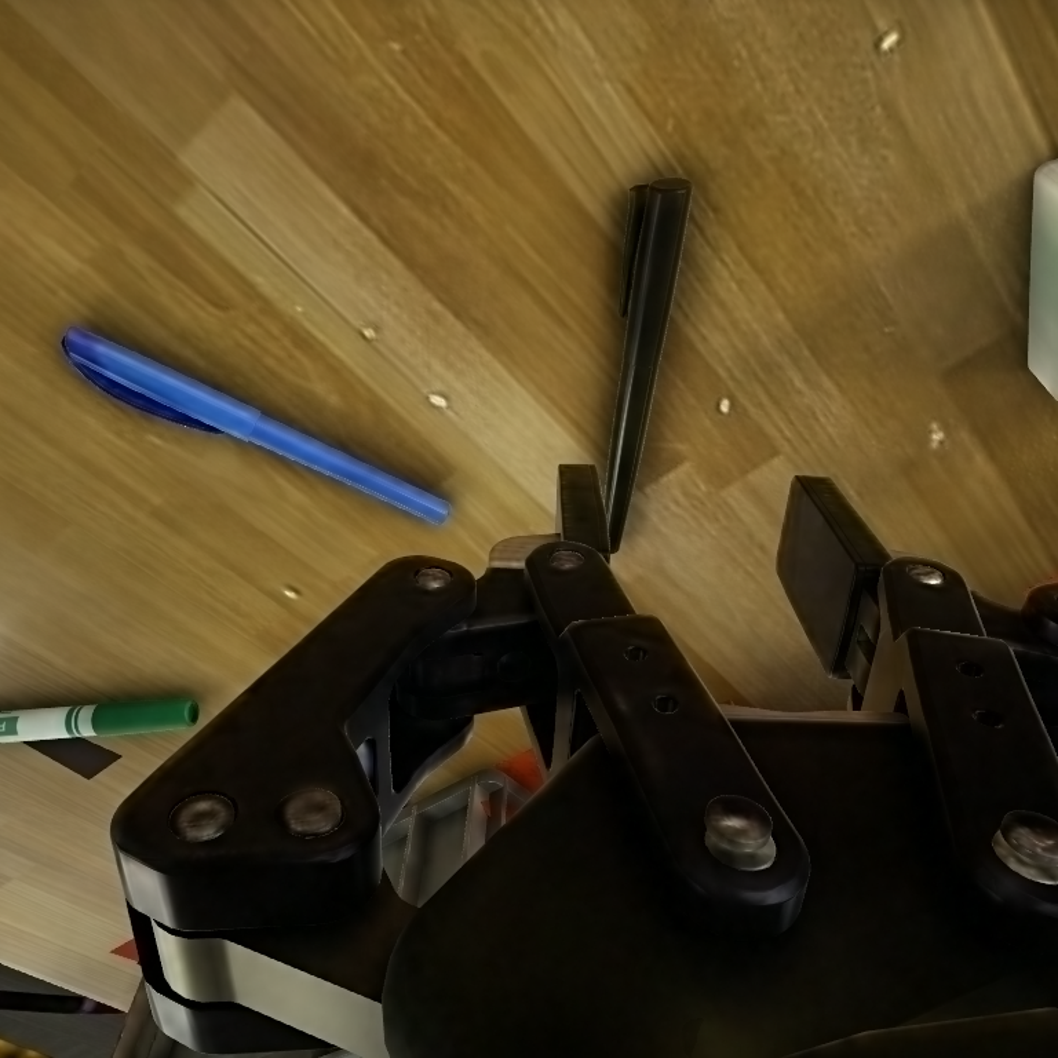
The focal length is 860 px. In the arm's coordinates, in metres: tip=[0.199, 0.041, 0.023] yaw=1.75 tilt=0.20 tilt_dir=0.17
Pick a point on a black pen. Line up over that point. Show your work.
Black pen: at (628, 453)
Where the gripper would land: (645, 289)
Error right in the image ≈ 0.002 m
Error up in the image ≈ -0.059 m
Image right, in the arm's axes = (cos(yaw), sin(yaw)) = (cos(1.75), sin(1.75)) = (-0.178, 0.984)
Image up, in the arm's axes = (-sin(yaw), cos(yaw)) = (-0.984, -0.178)
Move = error right × image right + error up × image up = 0.002 × (-0.178, 0.984) + (-0.059) × (-0.984, -0.178) = (0.058, 0.012) m
New position = tip + move = (0.199, 0.041) + (0.058, 0.012) = (0.257, 0.053) m
Length of the move = √(0.058² + 0.012²) = 0.059 m
Lined up before moving (within 0.02 m)? 0.059 ≥ 0.02, so no
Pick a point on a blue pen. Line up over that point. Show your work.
Blue pen: at (269, 433)
Where the gripper would land: (645, 289)
Error right in the image ≈ -0.119 m
Error up in the image ≈ -0.059 m
Image right, in the arm's axes = (cos(yaw), sin(yaw)) = (cos(1.75), sin(1.75)) = (-0.178, 0.984)
Image up, in the arm's axes = (-sin(yaw), cos(yaw)) = (-0.984, -0.178)
Move = error right × image right + error up × image up = -0.119 × (-0.178, 0.984) + (-0.059) × (-0.984, -0.178) = (0.079, -0.107) m
New position = tip + move = (0.199, 0.041) + (0.079, -0.107) = (0.278, -0.066) m
Length of the move = √(0.079² + (-0.107)²) = 0.133 m
Lined up before moving (within 0.02 m)? 0.133 ≥ 0.02, so no
